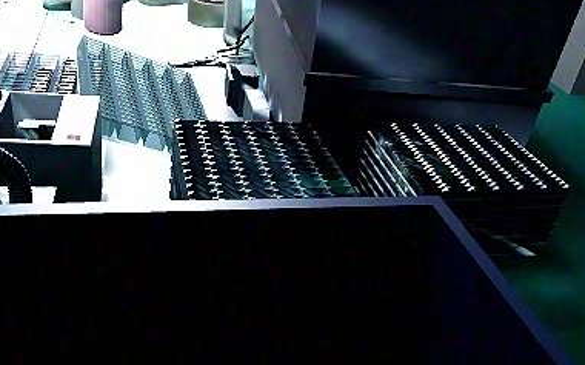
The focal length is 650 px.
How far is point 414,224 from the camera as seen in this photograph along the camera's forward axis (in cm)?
50.7

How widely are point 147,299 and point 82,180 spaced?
322 millimetres

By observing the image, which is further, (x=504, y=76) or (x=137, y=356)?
(x=504, y=76)

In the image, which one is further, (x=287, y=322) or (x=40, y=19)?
(x=40, y=19)

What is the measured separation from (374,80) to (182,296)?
0.54m

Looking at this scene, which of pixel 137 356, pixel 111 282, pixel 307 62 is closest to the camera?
pixel 111 282

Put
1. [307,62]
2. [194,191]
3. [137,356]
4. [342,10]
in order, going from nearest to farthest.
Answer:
[137,356]
[194,191]
[342,10]
[307,62]

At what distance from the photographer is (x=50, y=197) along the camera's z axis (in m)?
0.72

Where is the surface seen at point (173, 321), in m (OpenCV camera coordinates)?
(-0.091, 0.107, 0.499)

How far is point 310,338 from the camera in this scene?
54.9 cm

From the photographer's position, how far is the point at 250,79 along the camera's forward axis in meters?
1.12

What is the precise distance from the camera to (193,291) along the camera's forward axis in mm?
488

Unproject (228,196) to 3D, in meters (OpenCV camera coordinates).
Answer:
(-0.070, 0.015, 0.716)

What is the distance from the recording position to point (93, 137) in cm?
75.5

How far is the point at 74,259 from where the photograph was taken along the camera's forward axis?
0.45 meters

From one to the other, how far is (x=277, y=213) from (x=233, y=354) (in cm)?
14.4

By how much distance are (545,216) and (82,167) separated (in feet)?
2.00

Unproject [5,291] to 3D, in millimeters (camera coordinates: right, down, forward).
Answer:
(-194, 74, 447)

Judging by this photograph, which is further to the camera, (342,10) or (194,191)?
(342,10)

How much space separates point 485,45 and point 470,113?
110 mm

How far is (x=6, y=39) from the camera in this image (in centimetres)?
128.0

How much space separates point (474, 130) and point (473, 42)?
0.433ft

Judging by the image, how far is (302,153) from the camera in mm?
818
